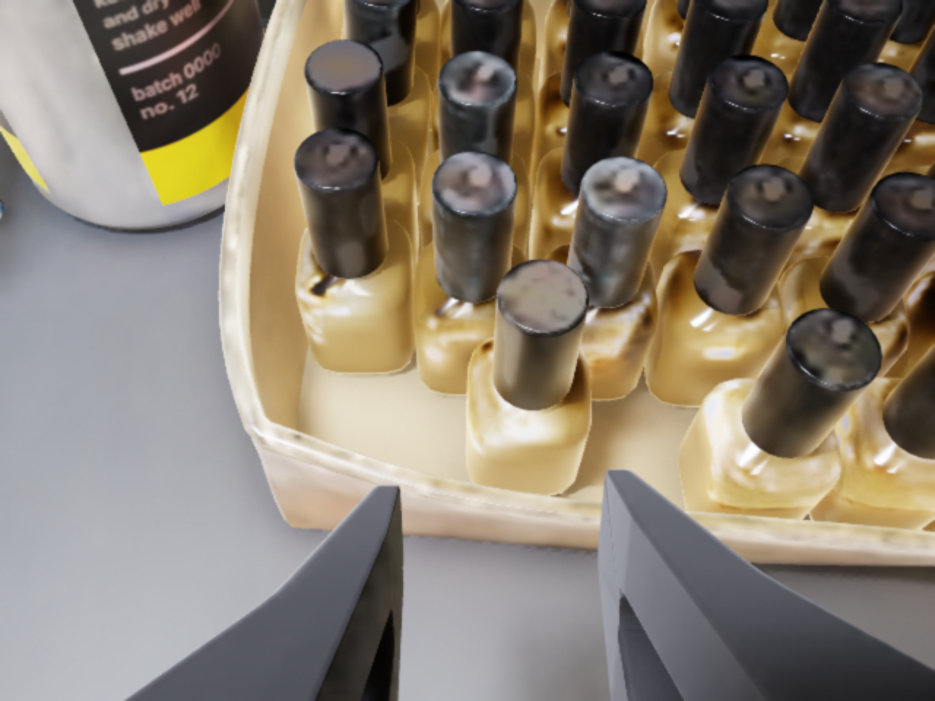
**Question:** Move the end effector until it points at pixel (x=92, y=148) — how far in each direction, sideways and vertical (cm)?
**Answer:** 9.0 cm left / 0.9 cm up.

**Question:** How far apart are the fingertips and pixel (x=425, y=194) (cm)?
**Answer:** 11.2 cm.

**Question:** Please report the left/right offset of pixel (x=148, y=142) from the gripper. I need it in cm.
**Answer:** 7.8 cm left.

**Question:** How much farther forward along the tool axis is pixel (x=92, y=148) than the fingertips (cm)?
**Answer:** 12.2 cm.

**Question:** fingertips to pixel (x=148, y=142), forward component along the approach axis only (cm)?
**Answer:** 12.4 cm.

